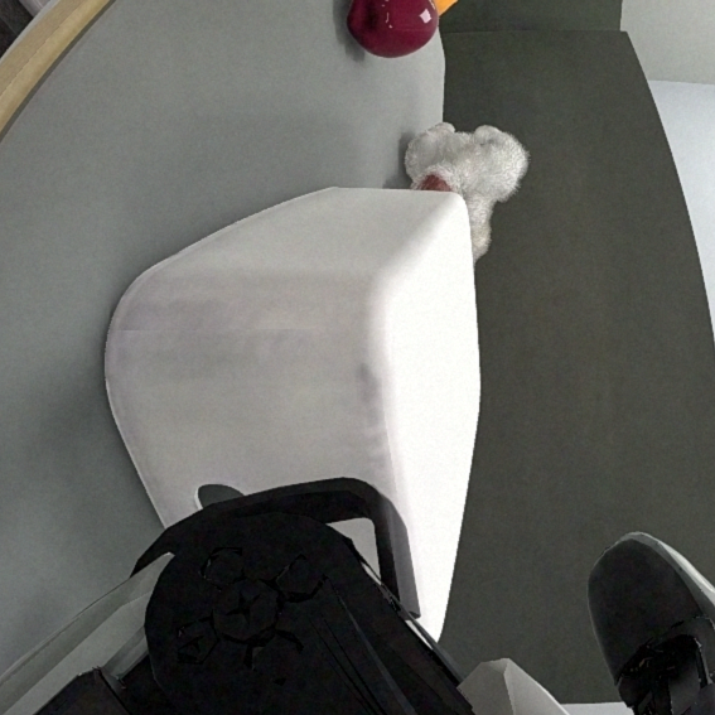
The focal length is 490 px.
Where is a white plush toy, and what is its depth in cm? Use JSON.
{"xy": [452, 156], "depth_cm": 51.9}
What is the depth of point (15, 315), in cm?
10.6
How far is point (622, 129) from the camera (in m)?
0.962
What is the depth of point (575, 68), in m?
1.051
